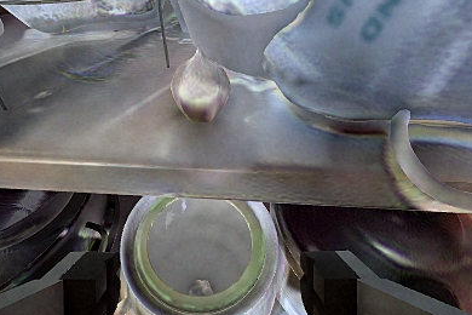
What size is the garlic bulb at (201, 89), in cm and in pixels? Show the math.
Actual size ≈ 4.1 cm
Endpoints: (179, 67), (222, 110)
Size in the image = √((222 - 179)² + (110 - 67)²) = 61 px
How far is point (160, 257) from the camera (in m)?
0.448
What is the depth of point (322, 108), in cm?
14.8
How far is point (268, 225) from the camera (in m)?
0.336
